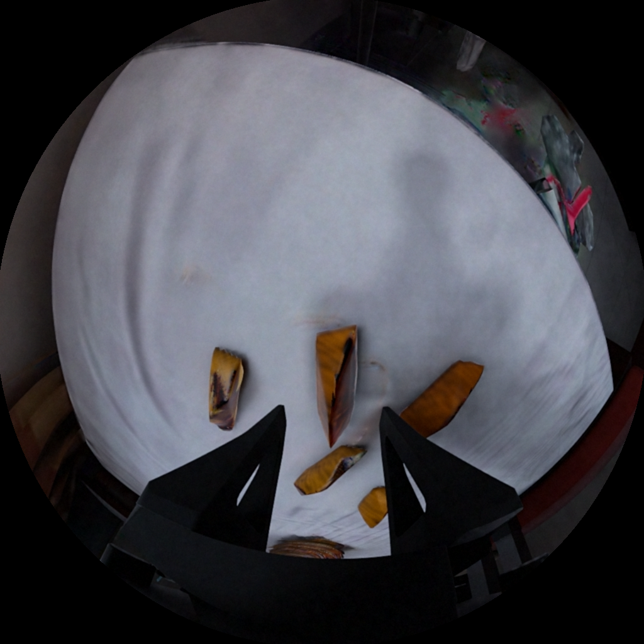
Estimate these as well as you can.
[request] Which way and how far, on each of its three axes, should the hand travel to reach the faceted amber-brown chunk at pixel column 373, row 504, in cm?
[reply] 5.0 to the right, 17.1 down, 2.0 forward
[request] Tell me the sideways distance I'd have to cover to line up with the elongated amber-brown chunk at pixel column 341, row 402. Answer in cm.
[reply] 0.5 to the right
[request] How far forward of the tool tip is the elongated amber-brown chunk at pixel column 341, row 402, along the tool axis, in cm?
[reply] 1.9
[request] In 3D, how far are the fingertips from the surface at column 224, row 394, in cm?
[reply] 7.2
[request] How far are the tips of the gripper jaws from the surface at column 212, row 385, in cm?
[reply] 8.5
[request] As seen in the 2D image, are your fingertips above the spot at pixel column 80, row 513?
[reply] yes
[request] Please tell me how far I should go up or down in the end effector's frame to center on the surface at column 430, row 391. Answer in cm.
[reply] 1.4 down
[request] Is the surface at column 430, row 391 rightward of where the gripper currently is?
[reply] yes
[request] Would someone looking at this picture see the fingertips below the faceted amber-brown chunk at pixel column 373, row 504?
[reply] no
